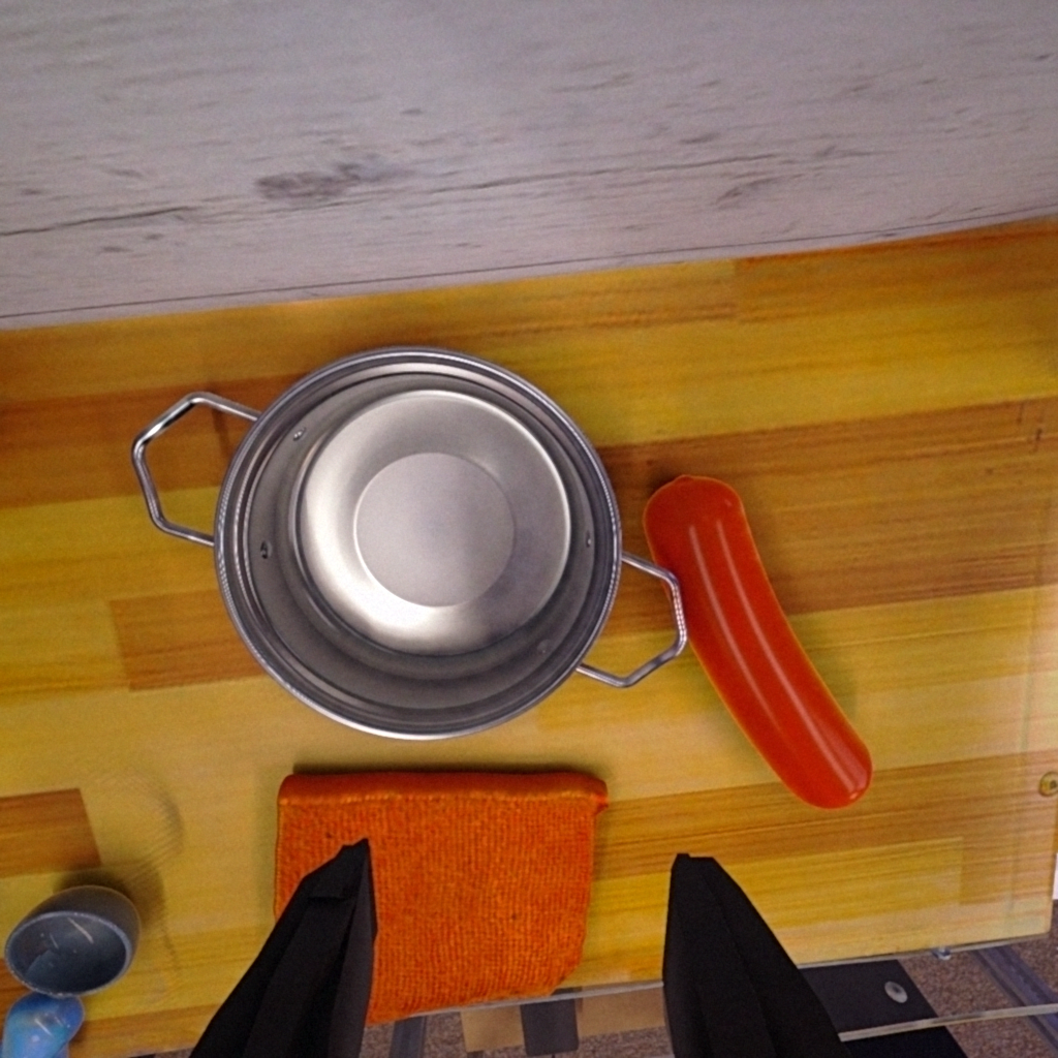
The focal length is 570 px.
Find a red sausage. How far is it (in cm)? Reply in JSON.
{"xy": [711, 554], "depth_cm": 14.6}
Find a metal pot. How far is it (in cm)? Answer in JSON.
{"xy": [481, 524], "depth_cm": 16.8}
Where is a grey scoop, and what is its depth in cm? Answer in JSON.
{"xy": [63, 950], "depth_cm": 18.6}
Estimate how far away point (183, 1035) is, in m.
0.202
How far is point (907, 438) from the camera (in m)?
0.171
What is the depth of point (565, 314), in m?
0.159
